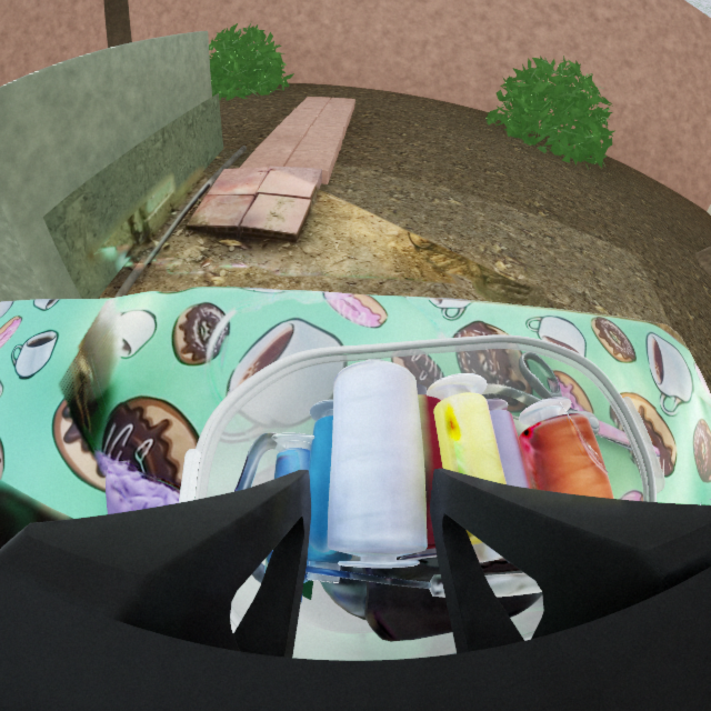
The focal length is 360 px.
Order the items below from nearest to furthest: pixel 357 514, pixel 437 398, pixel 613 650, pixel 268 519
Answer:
pixel 613 650, pixel 268 519, pixel 357 514, pixel 437 398

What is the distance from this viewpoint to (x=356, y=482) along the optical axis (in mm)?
93

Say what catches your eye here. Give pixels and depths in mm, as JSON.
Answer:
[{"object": "orange thread spool", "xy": [573, 460], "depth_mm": 104}, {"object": "white thread spool", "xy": [391, 468], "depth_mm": 94}, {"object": "yellow thread spool", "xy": [472, 414], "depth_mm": 114}]

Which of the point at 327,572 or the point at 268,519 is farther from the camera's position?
the point at 327,572

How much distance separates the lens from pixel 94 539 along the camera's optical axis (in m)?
0.025

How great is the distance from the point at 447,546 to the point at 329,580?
0.144 feet

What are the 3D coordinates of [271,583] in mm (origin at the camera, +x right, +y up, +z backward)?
(-19, -51, -67)

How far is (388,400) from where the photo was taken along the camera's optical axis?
0.345ft

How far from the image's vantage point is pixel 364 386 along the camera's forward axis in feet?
0.357

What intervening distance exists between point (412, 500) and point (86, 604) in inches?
3.39

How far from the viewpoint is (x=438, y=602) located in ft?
0.317

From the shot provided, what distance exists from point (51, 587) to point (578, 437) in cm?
13.7

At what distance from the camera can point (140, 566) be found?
22 mm

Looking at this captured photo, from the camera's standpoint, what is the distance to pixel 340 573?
3.74 inches

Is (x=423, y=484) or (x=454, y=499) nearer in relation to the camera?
(x=454, y=499)

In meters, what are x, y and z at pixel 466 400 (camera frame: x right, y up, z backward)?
(0.037, -0.015, -0.117)

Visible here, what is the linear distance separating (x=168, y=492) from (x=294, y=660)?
0.158m

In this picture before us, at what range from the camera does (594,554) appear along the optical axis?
2.7 cm
